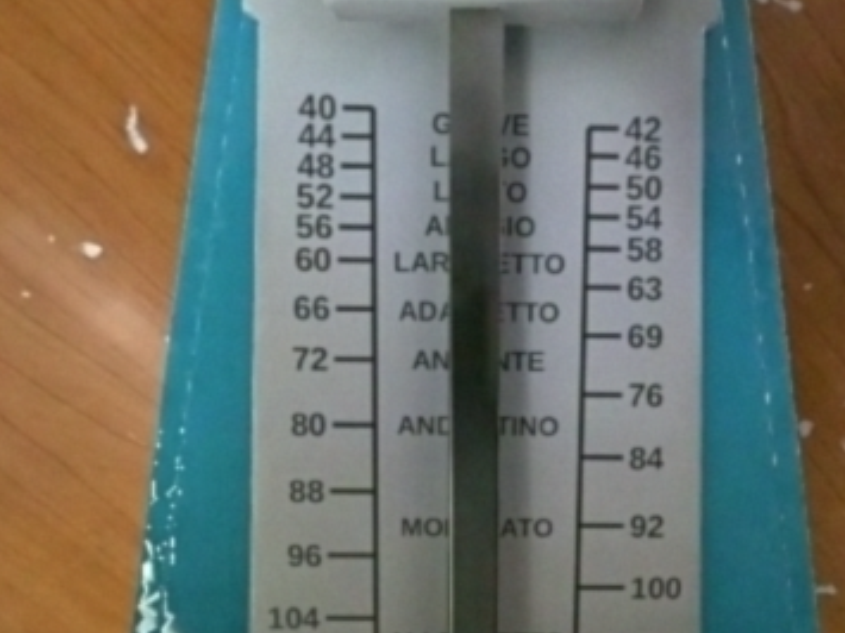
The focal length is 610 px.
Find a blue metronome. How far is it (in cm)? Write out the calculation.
Position in the image: (386, 522)
Edge pixels: (147, 499), (803, 499)
Apparent size = 803 − 147 = 656 px
True size ≈ 5.4 cm
Distance = focal length × true size ÷ apparent size = 610 × 5.4 ÷ 656 = 5.0 cm
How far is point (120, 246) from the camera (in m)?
0.156
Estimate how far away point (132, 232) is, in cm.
15.5
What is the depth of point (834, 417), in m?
0.175
